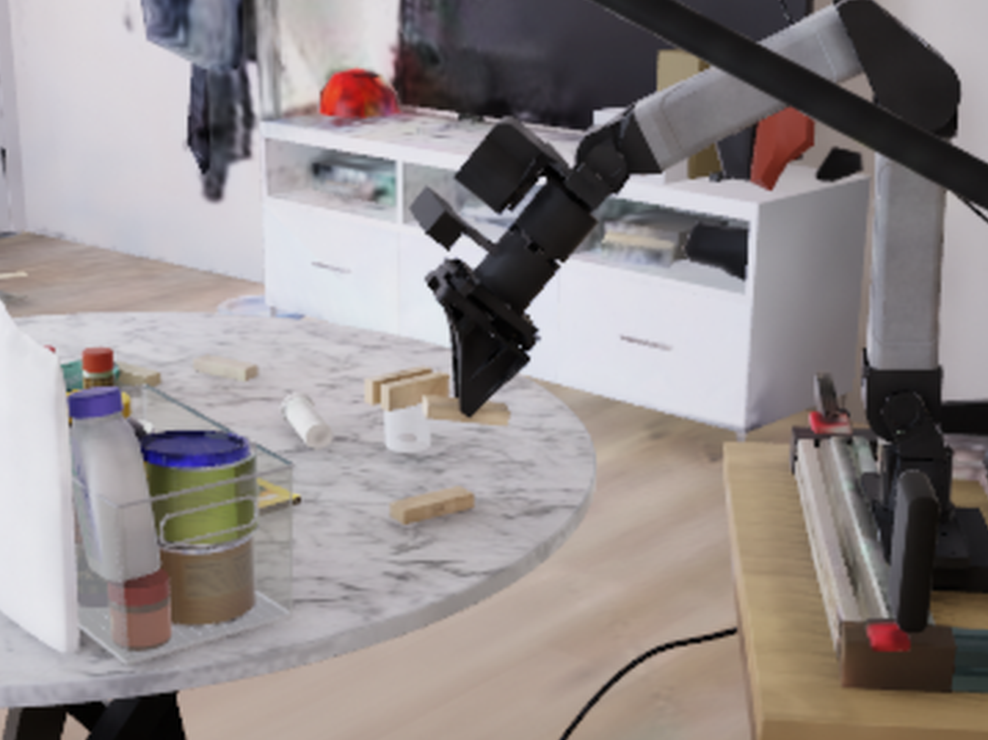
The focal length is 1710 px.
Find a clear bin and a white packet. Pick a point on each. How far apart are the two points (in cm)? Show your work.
Clear bin: at (230, 578), depth ≈ 128.2 cm
White packet: at (26, 481), depth ≈ 125.9 cm
Difference across the image ≈ 16.4 cm
Depth difference = 128.2 - 125.9 = 2.3 cm
Total distance = sqrt(difference across the image^2 + depth difference^2) = sqrt(16.4^2 + 2.3^2) = 16.6 cm
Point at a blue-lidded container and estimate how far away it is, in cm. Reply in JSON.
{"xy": [155, 454], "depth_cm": 126.2}
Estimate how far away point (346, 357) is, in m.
2.010
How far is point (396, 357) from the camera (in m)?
2.012
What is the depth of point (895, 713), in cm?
125.6
